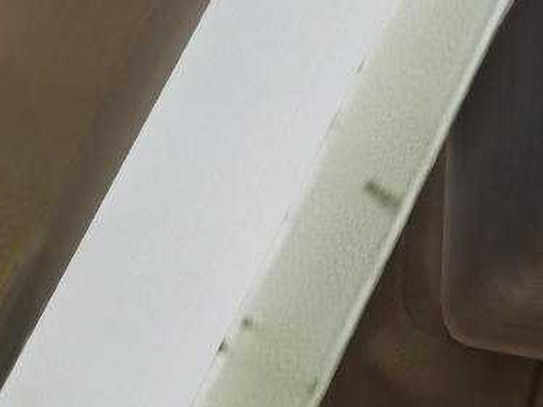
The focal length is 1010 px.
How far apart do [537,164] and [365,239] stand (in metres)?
0.10

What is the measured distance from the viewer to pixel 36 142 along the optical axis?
0.553 feet

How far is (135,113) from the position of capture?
19.2 cm

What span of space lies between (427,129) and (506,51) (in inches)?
5.82

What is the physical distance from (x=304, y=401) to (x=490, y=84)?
0.20 metres

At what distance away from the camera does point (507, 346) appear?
41.4cm

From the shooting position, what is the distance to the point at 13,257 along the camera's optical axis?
16.4cm

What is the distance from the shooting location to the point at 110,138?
18.4cm

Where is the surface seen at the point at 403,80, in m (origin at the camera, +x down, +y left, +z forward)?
(-0.025, -0.026, 0.202)

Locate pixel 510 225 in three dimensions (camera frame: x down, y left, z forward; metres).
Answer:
(0.007, -0.074, 0.310)

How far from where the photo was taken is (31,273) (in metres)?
0.17

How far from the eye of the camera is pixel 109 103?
0.17 m

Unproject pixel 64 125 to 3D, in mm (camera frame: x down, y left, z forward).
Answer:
(-13, 35, 169)

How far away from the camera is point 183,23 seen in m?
0.20

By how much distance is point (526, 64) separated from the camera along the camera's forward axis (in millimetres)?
304
